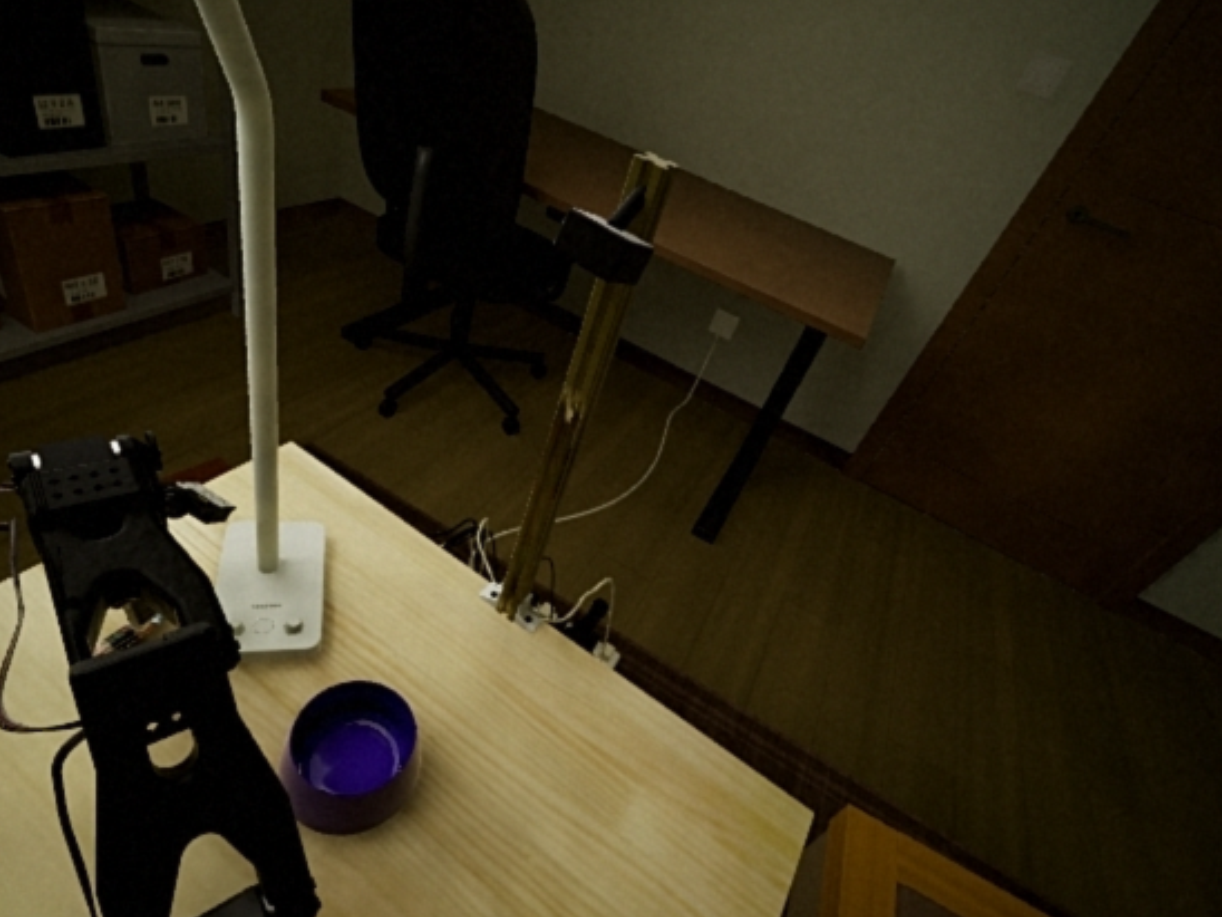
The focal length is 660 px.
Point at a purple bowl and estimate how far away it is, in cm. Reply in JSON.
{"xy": [360, 728], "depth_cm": 48.0}
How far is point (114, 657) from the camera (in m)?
0.255
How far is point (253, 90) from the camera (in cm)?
32.1
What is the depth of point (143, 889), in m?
0.250
